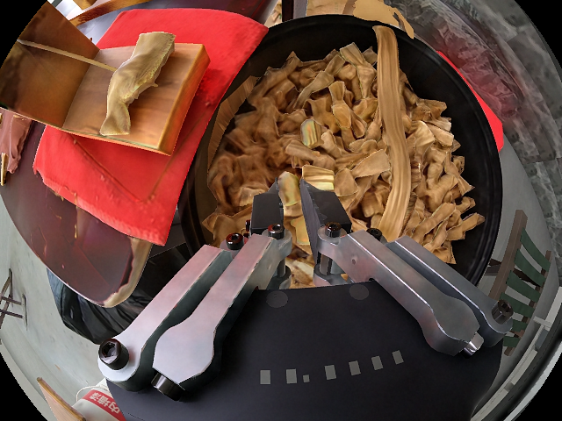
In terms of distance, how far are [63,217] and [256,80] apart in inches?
8.24

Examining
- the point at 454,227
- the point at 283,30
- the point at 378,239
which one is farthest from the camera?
the point at 454,227

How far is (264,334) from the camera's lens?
38 millimetres

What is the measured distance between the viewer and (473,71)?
0.457m

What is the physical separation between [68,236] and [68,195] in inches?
1.27

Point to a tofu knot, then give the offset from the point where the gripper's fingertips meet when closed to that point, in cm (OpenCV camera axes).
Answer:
[444,207], offset (18.2, 1.4, 6.4)

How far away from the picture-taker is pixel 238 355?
3.4 cm

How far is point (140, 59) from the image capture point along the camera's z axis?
67mm

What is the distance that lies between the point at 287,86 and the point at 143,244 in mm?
190

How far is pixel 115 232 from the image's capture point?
0.338 ft

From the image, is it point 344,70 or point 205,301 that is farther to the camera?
point 344,70

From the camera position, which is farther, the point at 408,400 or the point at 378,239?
the point at 378,239

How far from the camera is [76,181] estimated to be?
0.310 feet

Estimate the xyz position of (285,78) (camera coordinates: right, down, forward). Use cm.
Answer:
(0.5, -13.4, 19.3)

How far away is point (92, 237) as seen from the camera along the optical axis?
10.3 centimetres

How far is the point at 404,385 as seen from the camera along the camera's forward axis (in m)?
0.025

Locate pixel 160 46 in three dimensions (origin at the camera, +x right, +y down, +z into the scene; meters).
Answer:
(-0.057, -0.077, 0.070)

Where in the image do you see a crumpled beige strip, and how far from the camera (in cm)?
[148, 60], 6.9 cm

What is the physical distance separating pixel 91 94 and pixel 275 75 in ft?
0.531
